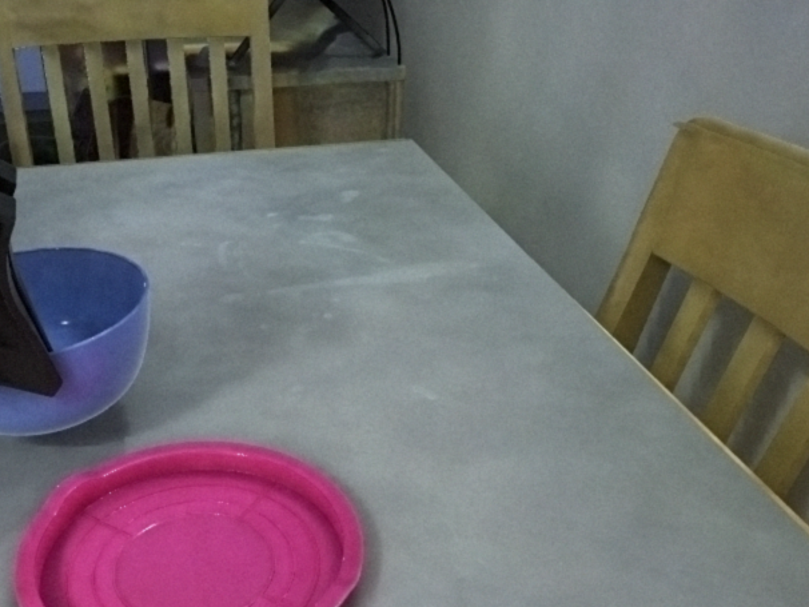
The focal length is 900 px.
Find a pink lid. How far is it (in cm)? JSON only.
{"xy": [254, 520], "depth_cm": 50.0}
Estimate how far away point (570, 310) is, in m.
0.709
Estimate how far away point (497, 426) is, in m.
0.576
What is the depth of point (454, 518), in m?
0.501
